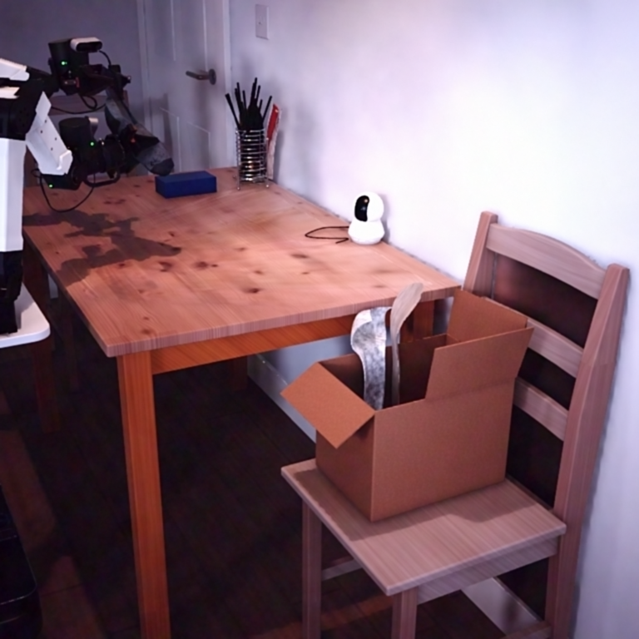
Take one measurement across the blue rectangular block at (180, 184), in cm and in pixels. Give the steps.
Physical span ≈ 16.9 cm
Opposite edges: (155, 188), (216, 180)
Span in pixels = √((216 − 155)² + (188 − 180)²) = 62 px
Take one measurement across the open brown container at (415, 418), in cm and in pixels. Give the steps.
Physical span ≈ 43.6 cm
Opposite edges: (319, 469), (521, 362)
Span in pixels = √((521 − 319)² + (469 − 362)²) = 229 px
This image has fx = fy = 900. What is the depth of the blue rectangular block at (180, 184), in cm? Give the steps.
Distance = focal length × physical span / span in pixels = 900 × 16.9 / 62 = 245.3 cm
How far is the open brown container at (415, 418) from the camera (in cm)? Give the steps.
Distance = focal length × physical span / span in pixels = 900 × 43.6 / 229 = 171.4 cm
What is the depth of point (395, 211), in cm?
210.4
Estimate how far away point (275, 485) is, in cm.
250.5
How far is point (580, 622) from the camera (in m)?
1.758
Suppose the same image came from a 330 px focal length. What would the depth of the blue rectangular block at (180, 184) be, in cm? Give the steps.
Distance = focal length × physical span / span in pixels = 330 × 16.9 / 62 = 90.0 cm
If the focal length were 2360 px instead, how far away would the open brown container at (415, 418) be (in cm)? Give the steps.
Distance = focal length × physical span / span in pixels = 2360 × 43.6 / 229 = 449.3 cm
